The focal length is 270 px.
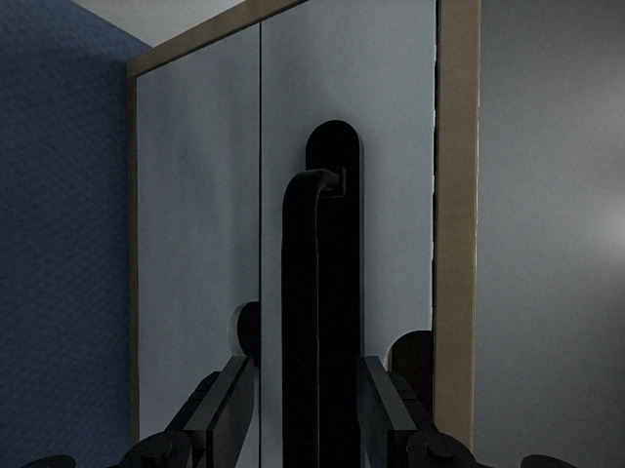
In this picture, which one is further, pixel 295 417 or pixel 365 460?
pixel 365 460

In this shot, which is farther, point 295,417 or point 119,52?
point 119,52

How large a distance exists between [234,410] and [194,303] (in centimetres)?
9.9

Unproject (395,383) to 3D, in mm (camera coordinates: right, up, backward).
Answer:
(25, -46, -82)

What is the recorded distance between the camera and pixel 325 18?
0.117 m

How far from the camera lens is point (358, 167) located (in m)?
0.103

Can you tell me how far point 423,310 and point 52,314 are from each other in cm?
19.9

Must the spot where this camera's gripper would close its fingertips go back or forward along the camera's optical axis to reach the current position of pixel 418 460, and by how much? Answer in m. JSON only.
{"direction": "back", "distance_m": 0.040}

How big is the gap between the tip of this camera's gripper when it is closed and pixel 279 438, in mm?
65

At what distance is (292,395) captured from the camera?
84 mm

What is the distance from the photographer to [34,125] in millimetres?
147

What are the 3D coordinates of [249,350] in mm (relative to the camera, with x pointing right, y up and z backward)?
(-63, -117, -271)

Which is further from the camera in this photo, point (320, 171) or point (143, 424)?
point (143, 424)

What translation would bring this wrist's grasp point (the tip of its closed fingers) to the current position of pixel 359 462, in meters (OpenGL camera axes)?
(0.021, -0.036, -0.014)

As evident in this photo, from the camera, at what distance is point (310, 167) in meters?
0.111

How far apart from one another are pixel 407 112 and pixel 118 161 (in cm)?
18.9

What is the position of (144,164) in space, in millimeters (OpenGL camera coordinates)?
(-113, 47, -181)

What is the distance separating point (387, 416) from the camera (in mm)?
62

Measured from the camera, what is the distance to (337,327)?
0.107m

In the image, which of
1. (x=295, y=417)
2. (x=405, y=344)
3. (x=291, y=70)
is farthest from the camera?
(x=405, y=344)

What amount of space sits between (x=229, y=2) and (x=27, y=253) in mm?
343

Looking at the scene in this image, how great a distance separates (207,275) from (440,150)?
0.433 feet

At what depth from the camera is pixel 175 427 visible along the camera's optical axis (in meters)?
0.064

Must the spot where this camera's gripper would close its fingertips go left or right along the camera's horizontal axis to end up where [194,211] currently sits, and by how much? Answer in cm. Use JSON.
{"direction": "left", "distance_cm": 6.6}

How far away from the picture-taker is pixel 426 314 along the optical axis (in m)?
0.100

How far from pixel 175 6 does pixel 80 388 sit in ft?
1.085

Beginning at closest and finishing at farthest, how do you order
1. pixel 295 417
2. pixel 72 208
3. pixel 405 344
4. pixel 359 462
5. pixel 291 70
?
pixel 295 417 → pixel 359 462 → pixel 291 70 → pixel 72 208 → pixel 405 344
